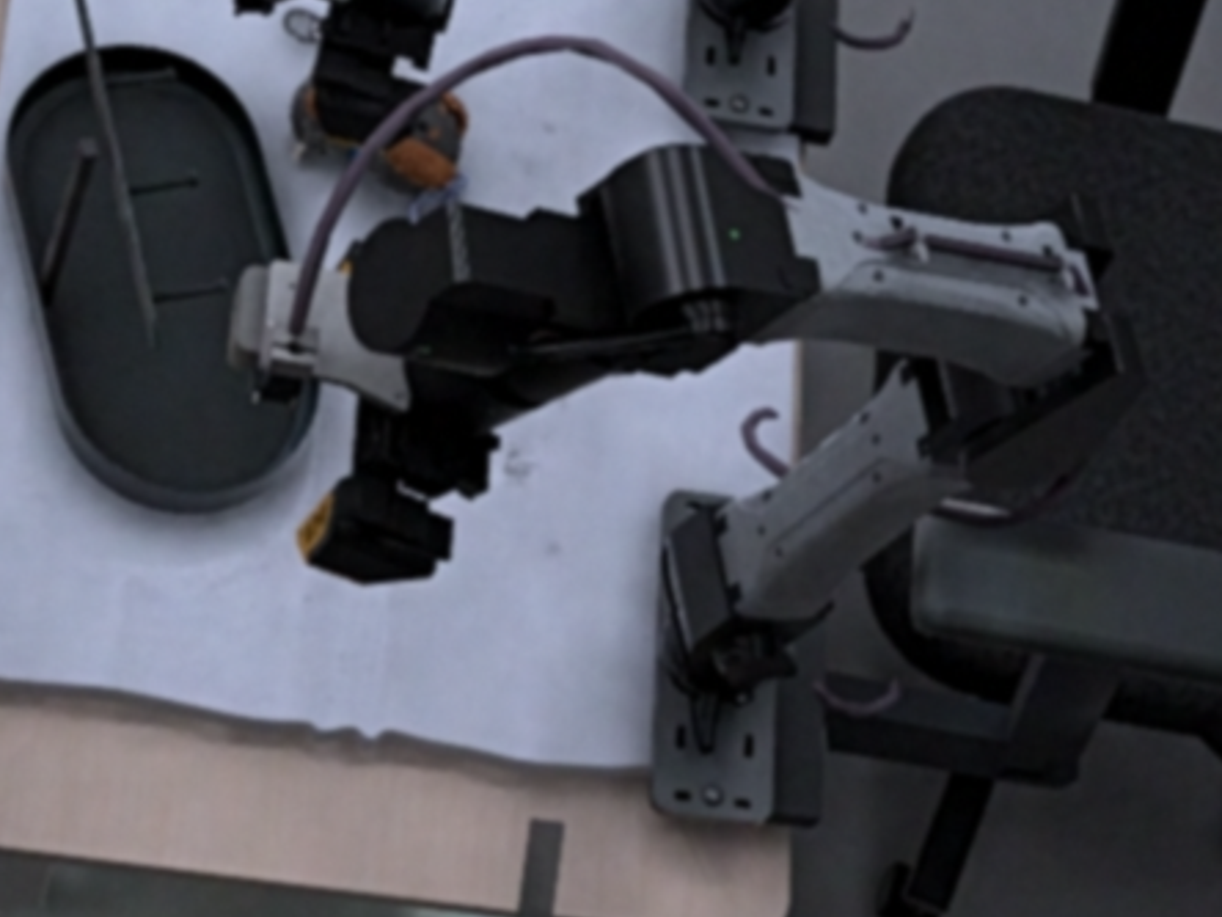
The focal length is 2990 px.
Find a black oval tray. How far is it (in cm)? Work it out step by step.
Pixel: (136, 133)
Opposite edges: (19, 252), (273, 192)
Apparent size = sqrt((273 - 19)^2 + (252 - 192)^2) = 261 px
True size: about 16.1 cm
Distance = focal length * true size / apparent size = 2990 * 16.1 / 261 = 184.4 cm
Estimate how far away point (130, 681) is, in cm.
166.4
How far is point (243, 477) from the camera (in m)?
1.725
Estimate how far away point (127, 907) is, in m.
2.178
